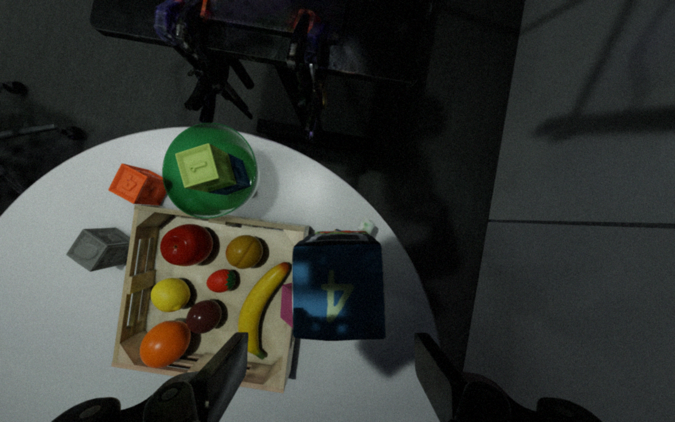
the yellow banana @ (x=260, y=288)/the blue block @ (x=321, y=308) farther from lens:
yellow banana
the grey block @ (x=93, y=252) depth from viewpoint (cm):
37.3
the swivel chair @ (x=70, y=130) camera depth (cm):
114.5
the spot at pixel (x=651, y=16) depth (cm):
59.6
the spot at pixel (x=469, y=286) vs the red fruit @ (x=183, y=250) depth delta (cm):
77.2
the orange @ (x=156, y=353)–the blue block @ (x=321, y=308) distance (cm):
35.8
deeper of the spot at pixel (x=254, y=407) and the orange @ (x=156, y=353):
spot at pixel (x=254, y=407)
